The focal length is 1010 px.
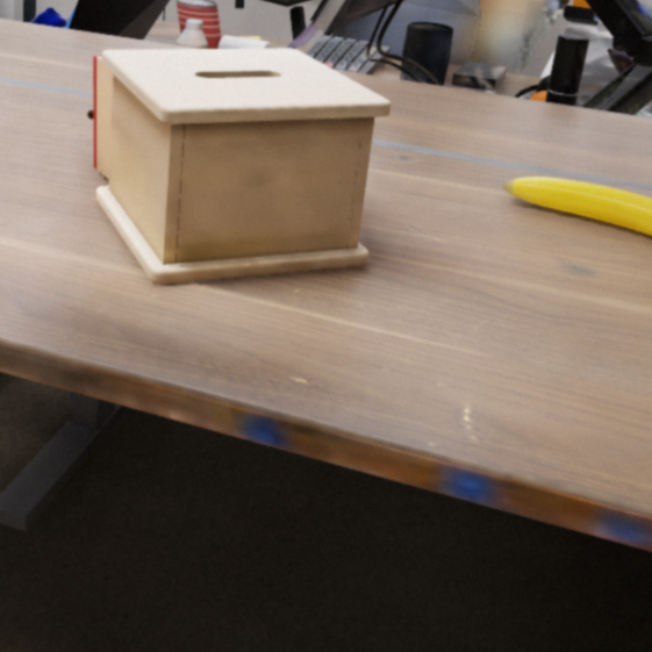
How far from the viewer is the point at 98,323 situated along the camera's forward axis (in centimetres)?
55.6

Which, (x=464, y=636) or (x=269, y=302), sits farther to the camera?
(x=464, y=636)

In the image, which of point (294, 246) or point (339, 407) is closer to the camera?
point (339, 407)

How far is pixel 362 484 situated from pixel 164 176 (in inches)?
55.80

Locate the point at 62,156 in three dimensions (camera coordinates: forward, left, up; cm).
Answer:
(79.5, 21.5, 13.8)

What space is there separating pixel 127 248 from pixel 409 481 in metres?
0.256

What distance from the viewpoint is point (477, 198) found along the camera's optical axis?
0.814 metres

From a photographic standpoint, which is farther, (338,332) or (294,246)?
(294,246)

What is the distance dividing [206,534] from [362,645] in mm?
328

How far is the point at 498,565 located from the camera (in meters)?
1.800

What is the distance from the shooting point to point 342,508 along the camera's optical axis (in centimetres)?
187.5

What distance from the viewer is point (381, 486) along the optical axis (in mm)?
1949

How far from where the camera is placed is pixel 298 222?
25.15 inches

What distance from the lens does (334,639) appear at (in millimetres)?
1595

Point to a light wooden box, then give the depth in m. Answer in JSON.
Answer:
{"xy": [187, 177], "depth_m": 0.590}

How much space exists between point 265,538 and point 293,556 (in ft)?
0.195

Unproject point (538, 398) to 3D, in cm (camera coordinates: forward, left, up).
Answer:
(54.5, -10.8, -3.5)

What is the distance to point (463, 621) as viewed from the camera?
167.1 cm
